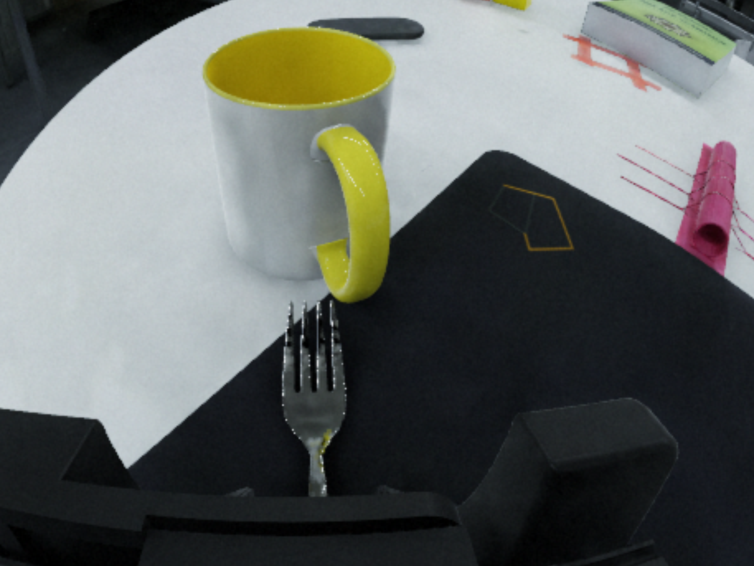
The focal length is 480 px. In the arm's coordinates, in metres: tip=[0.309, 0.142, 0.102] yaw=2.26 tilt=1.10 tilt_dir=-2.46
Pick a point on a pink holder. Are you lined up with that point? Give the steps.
Pink holder: at (711, 245)
Spot straight below the gripper: (314, 501)
Error right in the picture ≈ 0.272 m
Error up in the picture ≈ 0.129 m
Picture right, in the arm's axes = (cos(yaw), sin(yaw)) = (cos(2.26), sin(2.26)) = (-0.636, 0.772)
Picture up, in the arm's axes = (-sin(yaw), cos(yaw)) = (-0.772, -0.636)
Move = error right * picture right + error up * picture up = 0.272 * (-0.636, 0.772) + 0.129 * (-0.772, -0.636) = (-0.273, 0.128) m
Target = tip + move = (0.309, 0.142) + (-0.273, 0.128) = (0.036, 0.270) m
Distance to move = sqrt((-0.273)^2 + 0.128^2) = 0.302 m
Lined up (within 0.02 m)? 0.302 >= 0.02, so no
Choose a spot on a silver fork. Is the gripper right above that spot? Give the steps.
Silver fork: at (309, 416)
Spot straight below the gripper: (314, 501)
Error right in the picture ≈ -0.001 m
Error up in the picture ≈ 0.036 m
Picture right, in the arm's axes = (cos(yaw), sin(yaw)) = (cos(2.26), sin(2.26)) = (-0.636, 0.772)
Picture up, in the arm's axes = (-sin(yaw), cos(yaw)) = (-0.772, -0.636)
Move = error right * picture right + error up * picture up = -0.001 * (-0.636, 0.772) + 0.036 * (-0.772, -0.636) = (-0.027, -0.024) m
Target = tip + move = (0.309, 0.142) + (-0.027, -0.024) = (0.282, 0.118) m
Distance to move = sqrt((-0.027)^2 + (-0.024)^2) = 0.036 m
Lined up (within 0.02 m)? 0.036 >= 0.02, so no
